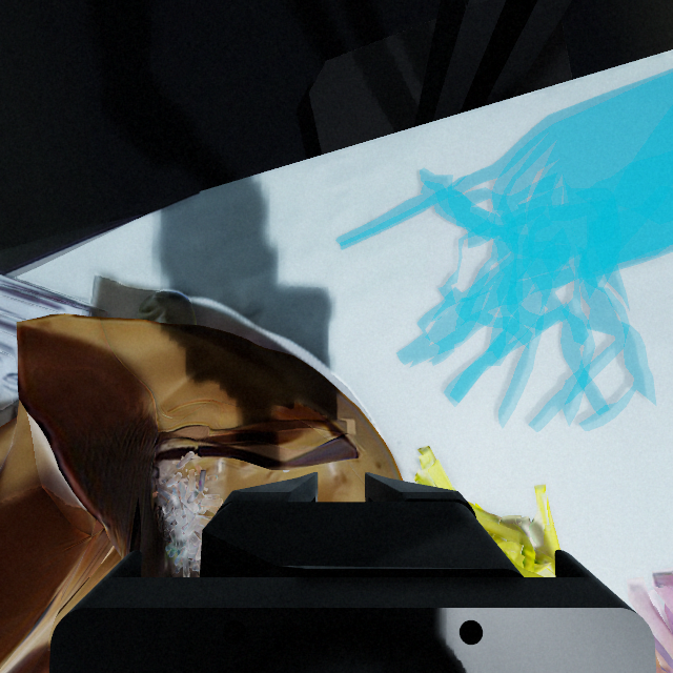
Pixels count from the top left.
Q1. hey which is further back, the blue fringed sheet at pixel (x=611, y=222) or the spot at pixel (x=28, y=385)
A: the spot at pixel (x=28, y=385)
B: the blue fringed sheet at pixel (x=611, y=222)
A1. B

Q2. How far does the spot at pixel (x=41, y=481) lie from the point of view of this shot?
A: 27.5 centimeters
B: 15.1 centimeters
C: 8.3 centimeters
A2. B

Q3. Find the distance between the spot at pixel (x=362, y=423) and the camera.
A: 19.2 centimeters
B: 34.7 centimeters
A3. A

Q4. Work out whether the spot at pixel (x=105, y=376) or the spot at pixel (x=244, y=475) is the more distant one.
A: the spot at pixel (x=244, y=475)
B: the spot at pixel (x=105, y=376)
A4. A

Q5. Distance of the blue fringed sheet at pixel (x=611, y=222) relative to the spot at pixel (x=401, y=61)?
A: 77.6 centimeters
B: 40.4 centimeters
C: 11.0 centimeters
D: 21.0 centimeters
A5. A

Q6. Need depth of the spot at pixel (x=454, y=620) from the camera.
A: 4.4 centimeters
B: 2.9 centimeters
A6. A

